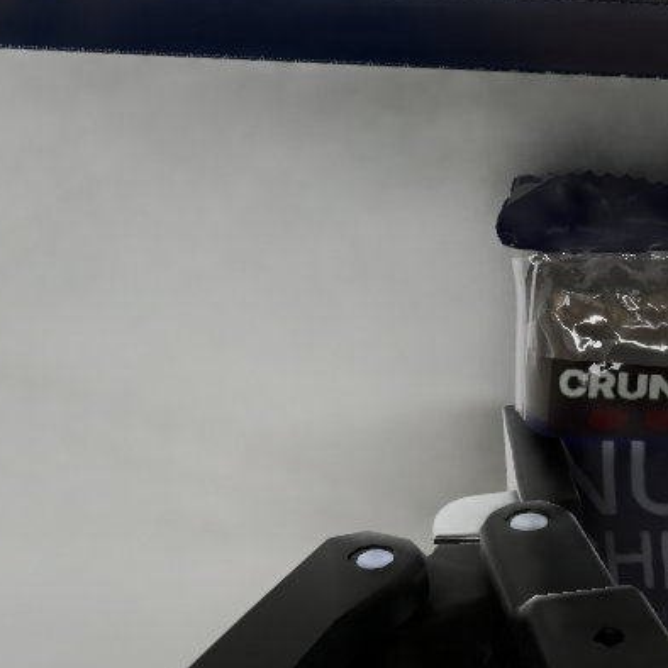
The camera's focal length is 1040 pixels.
Q: how much behind point (355, 229) is point (155, 512)
Report lengths in inches.
A: 2.0
Q: Which of these two is further from the camera: point (92, 560), point (606, 167)?
A: point (92, 560)
Q: How far are point (83, 27) and point (92, 560) from each other, in inches?
A: 4.6
